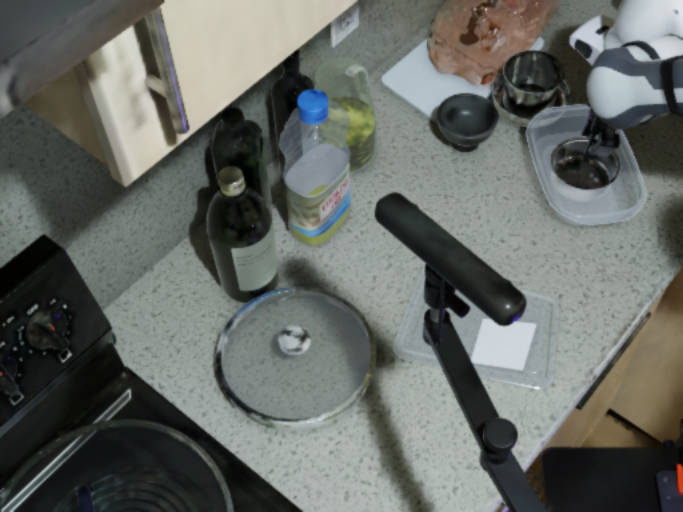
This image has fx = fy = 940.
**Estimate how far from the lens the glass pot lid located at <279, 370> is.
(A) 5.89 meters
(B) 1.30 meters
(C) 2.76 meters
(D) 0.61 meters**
B

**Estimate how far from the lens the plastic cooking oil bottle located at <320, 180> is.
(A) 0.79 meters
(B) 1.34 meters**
B

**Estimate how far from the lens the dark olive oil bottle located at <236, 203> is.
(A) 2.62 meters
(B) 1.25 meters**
B

